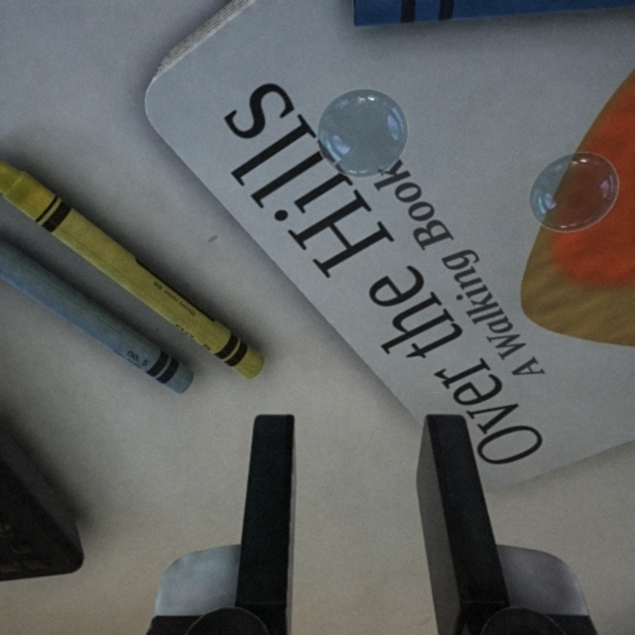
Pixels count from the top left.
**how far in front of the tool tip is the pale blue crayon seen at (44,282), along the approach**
2.2 in

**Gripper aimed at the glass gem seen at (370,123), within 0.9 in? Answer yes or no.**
No

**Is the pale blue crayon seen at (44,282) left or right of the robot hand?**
Left

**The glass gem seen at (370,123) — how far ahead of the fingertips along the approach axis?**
1.5 in

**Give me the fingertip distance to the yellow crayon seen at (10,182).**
3.9 in

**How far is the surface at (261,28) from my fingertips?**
3.2 in

